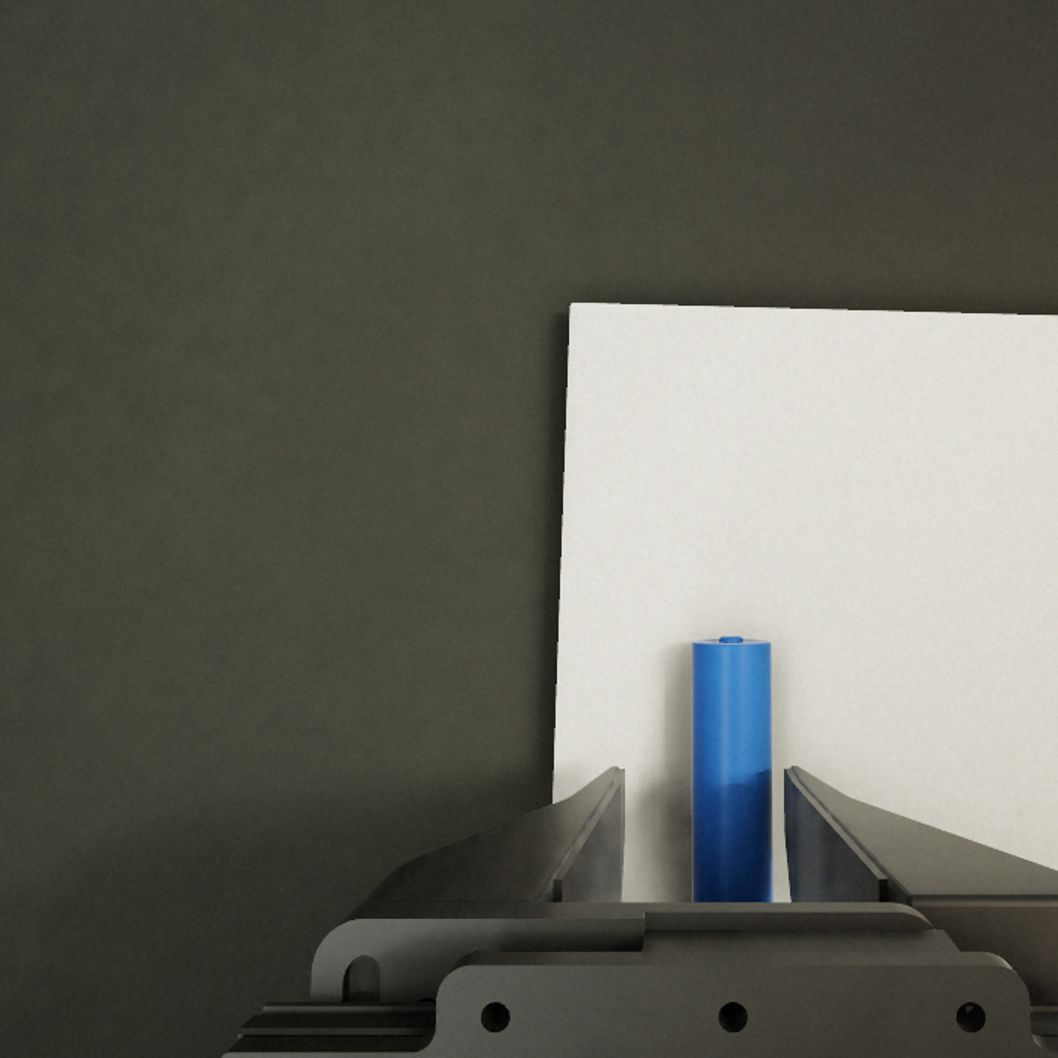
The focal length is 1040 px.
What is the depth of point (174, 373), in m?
0.208
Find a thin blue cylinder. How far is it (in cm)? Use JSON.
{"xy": [733, 780], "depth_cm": 18.1}
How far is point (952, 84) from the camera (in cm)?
21.2
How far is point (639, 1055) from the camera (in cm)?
8.7
